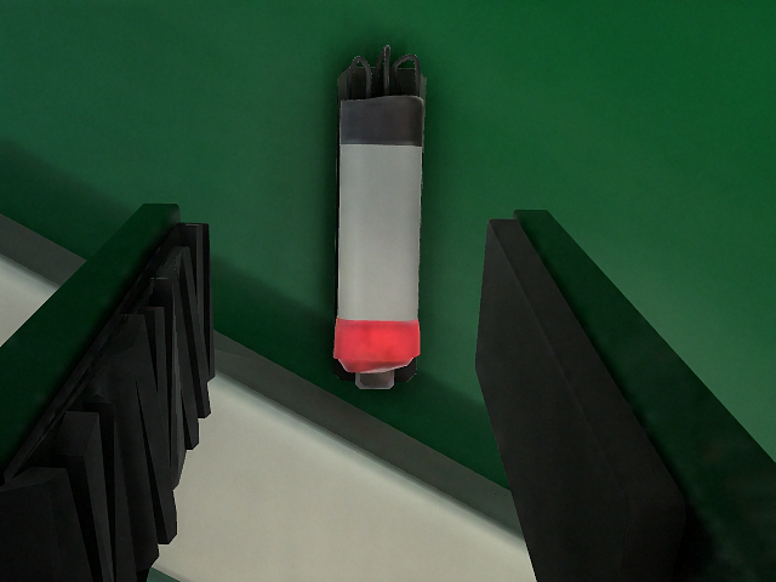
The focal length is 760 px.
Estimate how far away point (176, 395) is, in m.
0.067
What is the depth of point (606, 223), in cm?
17.2
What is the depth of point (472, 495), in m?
0.163
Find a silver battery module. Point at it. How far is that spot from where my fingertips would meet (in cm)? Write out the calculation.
Where the fingertips would meet: at (347, 293), depth ≈ 8.6 cm
Silver battery module: at (365, 108), depth ≈ 15.1 cm
Forward = object depth - fingertip depth = 15.1 - 8.6 = 6.5 cm
Right of the fingertips ≈ 0.0 cm
Down from the fingertips ≈ -3.7 cm
Total distance = sqrt(forward^2 + right^2 + down^2) = sqrt(6.5^2 + 0.0^2 + (-3.7)^2) = 7.5 cm
